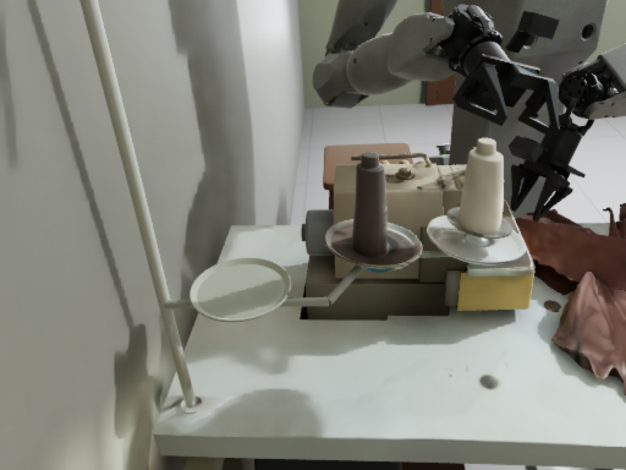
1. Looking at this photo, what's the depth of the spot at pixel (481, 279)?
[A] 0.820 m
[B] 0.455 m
A
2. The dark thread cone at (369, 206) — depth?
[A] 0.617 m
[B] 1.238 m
A
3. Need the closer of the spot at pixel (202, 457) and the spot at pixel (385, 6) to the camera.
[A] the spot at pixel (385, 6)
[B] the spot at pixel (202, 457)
B
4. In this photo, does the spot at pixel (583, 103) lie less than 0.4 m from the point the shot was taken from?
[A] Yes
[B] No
B
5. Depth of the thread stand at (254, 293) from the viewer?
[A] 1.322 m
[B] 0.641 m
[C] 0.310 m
B
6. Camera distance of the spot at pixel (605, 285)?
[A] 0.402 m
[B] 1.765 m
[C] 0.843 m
C
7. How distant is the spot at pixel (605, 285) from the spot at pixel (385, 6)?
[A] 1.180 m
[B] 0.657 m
B
